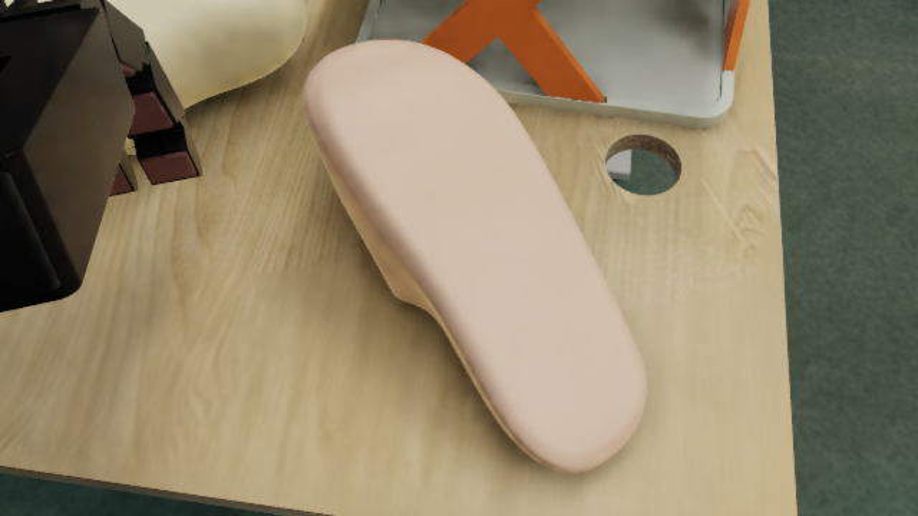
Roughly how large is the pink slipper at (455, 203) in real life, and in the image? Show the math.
Actual size ≈ 25.5 cm
Endpoints: (364, 41), (601, 462)
Size in pixels = √((601 − 364)² + (462 − 41)²) = 483 px
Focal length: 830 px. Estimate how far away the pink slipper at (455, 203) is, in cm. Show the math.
Depth = focal length × actual size ÷ size in pixels = 830 × 25.5 ÷ 483 = 43.8 cm
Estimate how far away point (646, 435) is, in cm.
45.0
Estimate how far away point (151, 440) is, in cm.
45.0
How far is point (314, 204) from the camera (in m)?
0.527
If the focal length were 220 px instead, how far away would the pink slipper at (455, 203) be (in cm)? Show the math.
Depth = focal length × actual size ÷ size in pixels = 220 × 25.5 ÷ 483 = 11.6 cm
